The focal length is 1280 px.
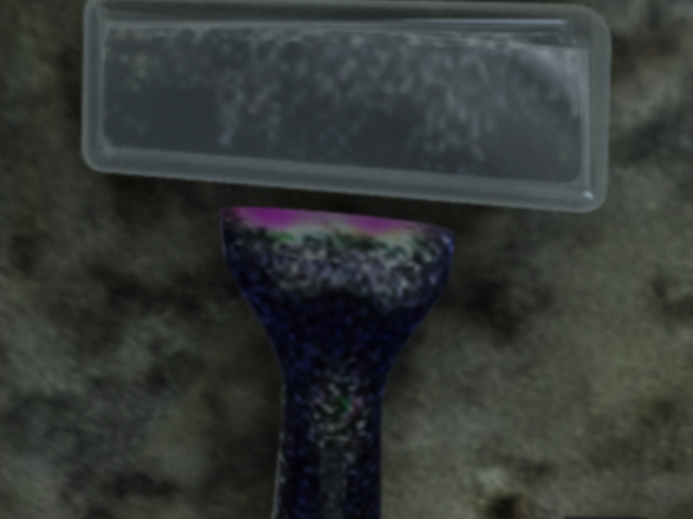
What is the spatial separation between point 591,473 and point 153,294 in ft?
0.168

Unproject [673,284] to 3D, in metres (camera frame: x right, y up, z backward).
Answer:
(0.031, -0.002, -0.126)

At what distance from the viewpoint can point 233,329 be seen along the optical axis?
0.126 m

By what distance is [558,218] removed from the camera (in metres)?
0.122

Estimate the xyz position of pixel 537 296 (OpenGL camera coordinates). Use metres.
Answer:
(0.018, -0.004, -0.126)

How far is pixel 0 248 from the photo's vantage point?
12.0cm

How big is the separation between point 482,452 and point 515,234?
0.027 metres

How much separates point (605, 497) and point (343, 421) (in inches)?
1.85

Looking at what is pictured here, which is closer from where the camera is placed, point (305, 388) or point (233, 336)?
point (305, 388)

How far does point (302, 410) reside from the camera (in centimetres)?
10.6

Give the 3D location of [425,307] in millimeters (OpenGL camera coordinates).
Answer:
(6, -4, -104)

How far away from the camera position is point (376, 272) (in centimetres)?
10.3

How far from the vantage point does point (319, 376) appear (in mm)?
105

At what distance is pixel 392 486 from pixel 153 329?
0.107ft

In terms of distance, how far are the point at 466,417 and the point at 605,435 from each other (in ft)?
0.049

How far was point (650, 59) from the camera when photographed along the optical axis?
0.371ft

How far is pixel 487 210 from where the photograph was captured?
121 mm

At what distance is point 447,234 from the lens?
105mm

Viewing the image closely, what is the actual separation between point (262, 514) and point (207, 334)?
0.082 ft
